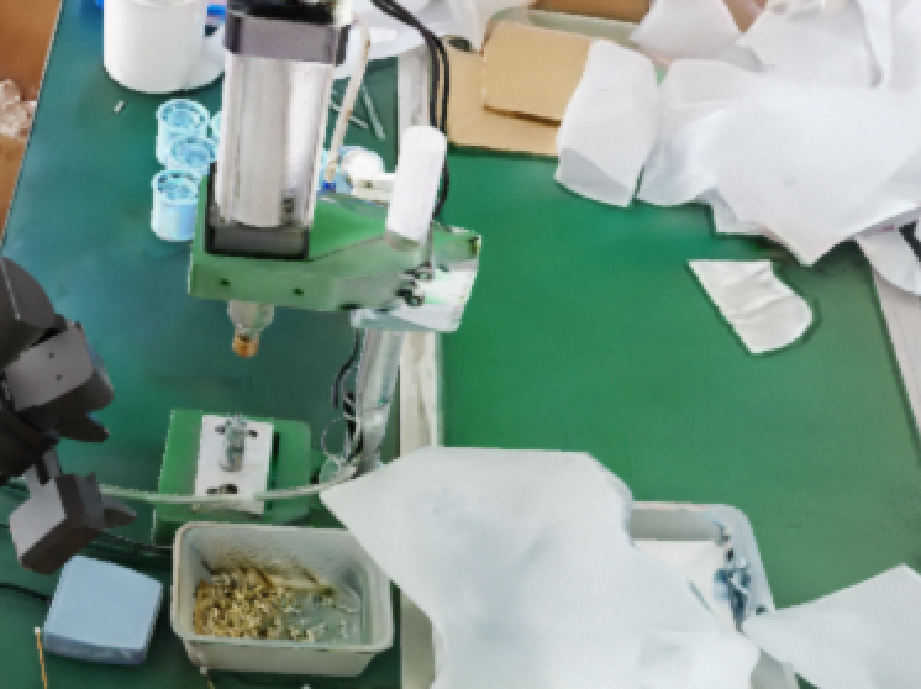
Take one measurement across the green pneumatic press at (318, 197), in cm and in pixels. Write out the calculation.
Real size ≈ 17.7 cm
Edges: (200, 180), (431, 214)
Size in pixels = √((431 - 200)² + (214 - 180)²) = 233 px
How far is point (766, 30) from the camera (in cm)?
182.4
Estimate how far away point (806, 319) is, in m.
1.61
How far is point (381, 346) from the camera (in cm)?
117.6
